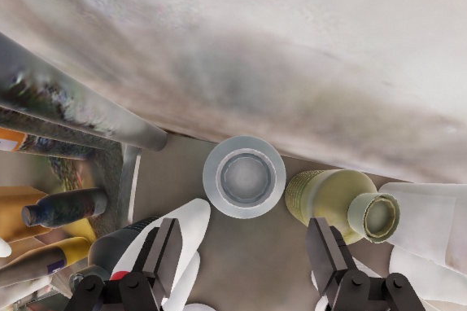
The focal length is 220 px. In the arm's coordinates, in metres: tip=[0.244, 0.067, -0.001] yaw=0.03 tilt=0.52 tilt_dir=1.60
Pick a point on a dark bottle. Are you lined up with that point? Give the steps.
Dark bottle: at (74, 203)
Spot straight below the gripper: (242, 207)
Error right in the image ~ -0.258 m
Error up in the image ~ -0.022 m
Image right, in the arm's axes = (cos(yaw), sin(yaw)) = (cos(0.03), sin(0.03)) = (1.000, 0.030)
Image up, in the arm's axes = (-sin(yaw), cos(yaw)) = (-0.030, 1.000)
Move = error right * image right + error up * image up = -0.258 * (1.000, 0.030) + (-0.022) * (-0.030, 1.000) = (-0.257, -0.030) m
Goal = tip + move = (0.244, 0.067) + (-0.257, -0.030) = (-0.013, 0.037) m
Distance to move = sqrt((-0.257)**2 + (-0.030)**2) = 0.259 m
Lined up (within 0.02 m)? 0.259 >= 0.02, so no
